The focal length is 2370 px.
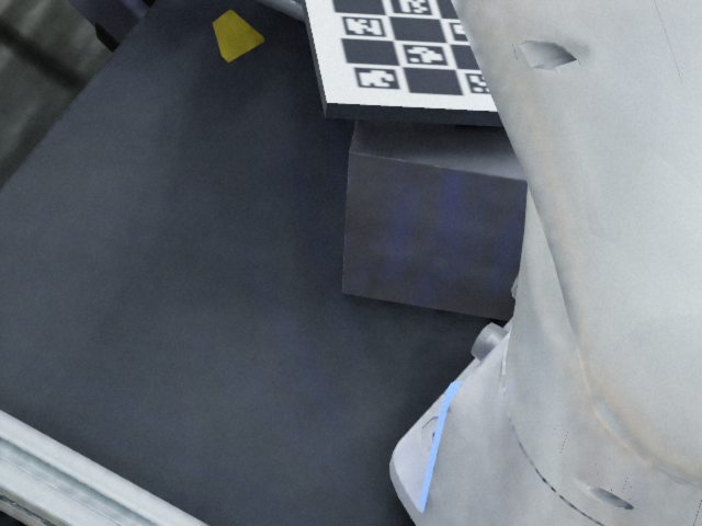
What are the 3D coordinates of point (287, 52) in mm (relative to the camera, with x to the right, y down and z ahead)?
(-26, -88, 983)

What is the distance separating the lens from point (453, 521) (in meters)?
0.805

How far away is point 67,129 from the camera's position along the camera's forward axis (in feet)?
3.147

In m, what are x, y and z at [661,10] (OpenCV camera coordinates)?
(0.060, -0.049, 0.456)

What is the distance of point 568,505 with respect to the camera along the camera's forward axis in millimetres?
702

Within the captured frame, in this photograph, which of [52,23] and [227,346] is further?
[52,23]

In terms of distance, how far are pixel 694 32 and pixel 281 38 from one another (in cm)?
54.1

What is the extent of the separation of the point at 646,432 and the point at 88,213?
47.5cm

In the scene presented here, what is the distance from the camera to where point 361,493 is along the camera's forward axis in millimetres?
877

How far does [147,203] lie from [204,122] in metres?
0.045

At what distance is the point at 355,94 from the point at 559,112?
343 mm

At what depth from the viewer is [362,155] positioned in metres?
0.839

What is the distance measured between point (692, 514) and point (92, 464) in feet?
0.813

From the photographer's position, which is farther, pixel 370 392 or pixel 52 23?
pixel 52 23

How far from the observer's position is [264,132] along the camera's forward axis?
37.87 inches

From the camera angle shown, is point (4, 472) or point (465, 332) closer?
point (4, 472)

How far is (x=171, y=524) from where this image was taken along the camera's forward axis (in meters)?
0.824

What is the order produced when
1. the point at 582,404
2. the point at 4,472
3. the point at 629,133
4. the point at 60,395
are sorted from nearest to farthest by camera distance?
the point at 629,133, the point at 582,404, the point at 4,472, the point at 60,395

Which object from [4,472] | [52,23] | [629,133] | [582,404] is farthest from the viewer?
[52,23]

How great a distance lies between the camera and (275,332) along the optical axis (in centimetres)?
91.3

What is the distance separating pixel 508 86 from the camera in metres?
0.493

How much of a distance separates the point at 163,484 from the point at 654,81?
1.472 ft

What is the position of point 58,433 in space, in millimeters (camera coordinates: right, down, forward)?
(-109, 64, 887)
